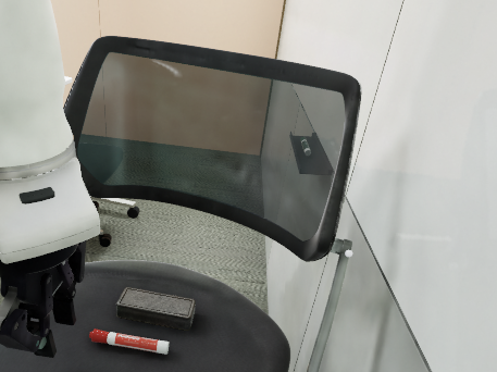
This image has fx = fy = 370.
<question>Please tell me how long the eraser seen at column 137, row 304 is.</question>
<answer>128 millimetres.</answer>
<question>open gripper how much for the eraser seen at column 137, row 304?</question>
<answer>54 millimetres.</answer>
